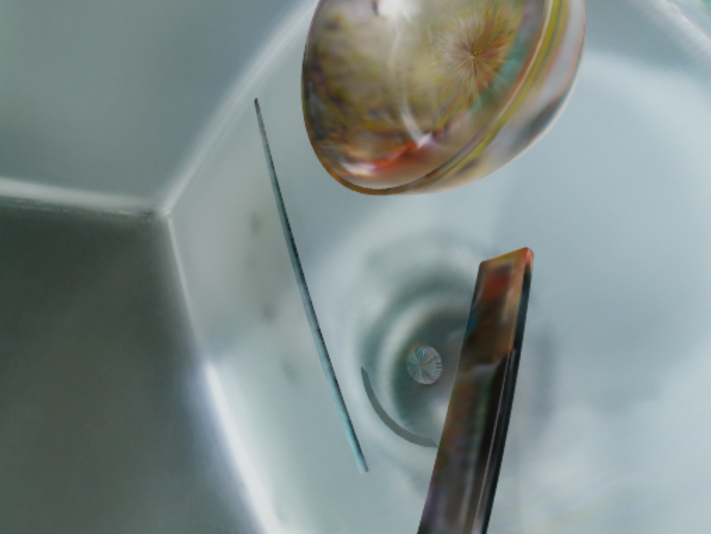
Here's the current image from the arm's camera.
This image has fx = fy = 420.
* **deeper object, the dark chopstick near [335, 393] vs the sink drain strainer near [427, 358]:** dark chopstick
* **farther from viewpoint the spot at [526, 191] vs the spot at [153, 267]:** spot at [153, 267]
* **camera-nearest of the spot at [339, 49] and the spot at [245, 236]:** spot at [339, 49]
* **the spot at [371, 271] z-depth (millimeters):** 210
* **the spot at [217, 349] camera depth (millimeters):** 309
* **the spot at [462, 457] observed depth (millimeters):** 75
